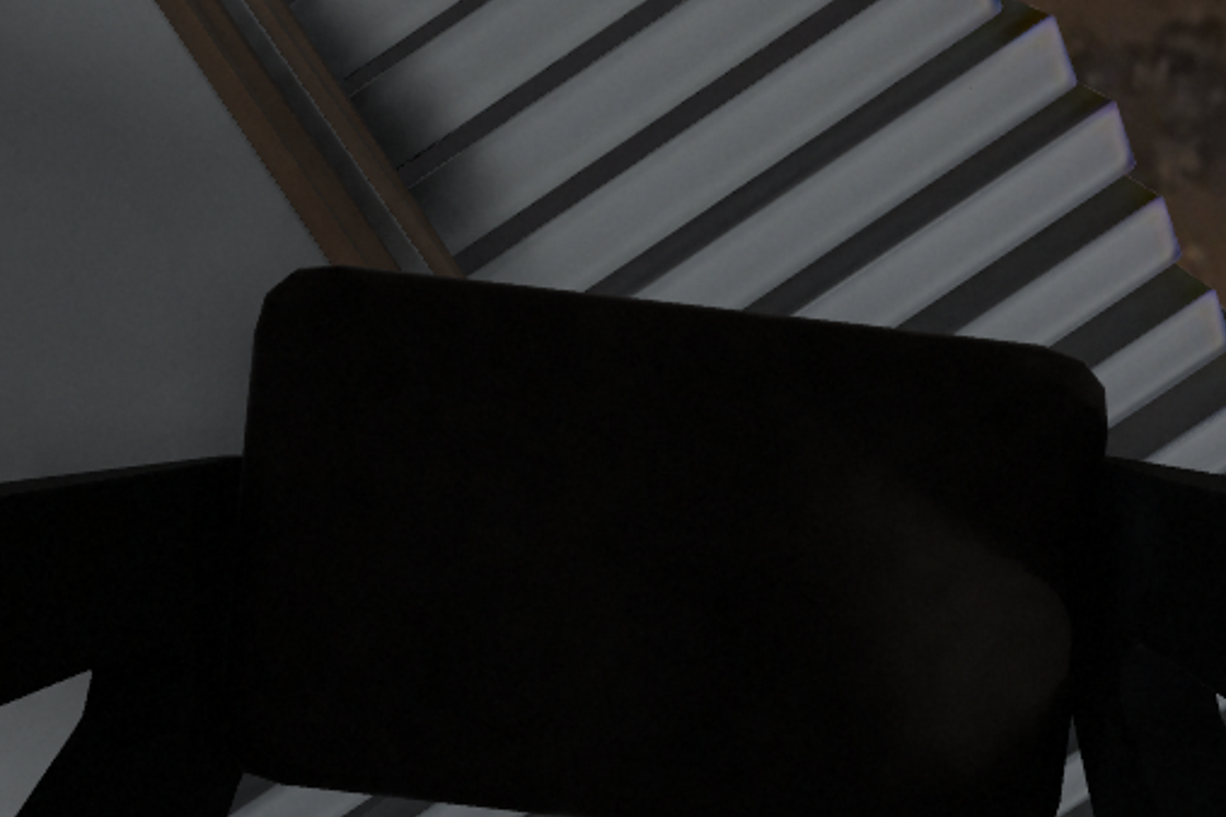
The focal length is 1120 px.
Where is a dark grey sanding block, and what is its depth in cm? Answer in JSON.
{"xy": [685, 603], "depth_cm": 7.0}
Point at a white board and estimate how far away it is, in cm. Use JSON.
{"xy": [259, 25], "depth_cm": 14.6}
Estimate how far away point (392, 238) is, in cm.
14.6
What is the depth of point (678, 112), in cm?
18.2
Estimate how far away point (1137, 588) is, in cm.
6.3
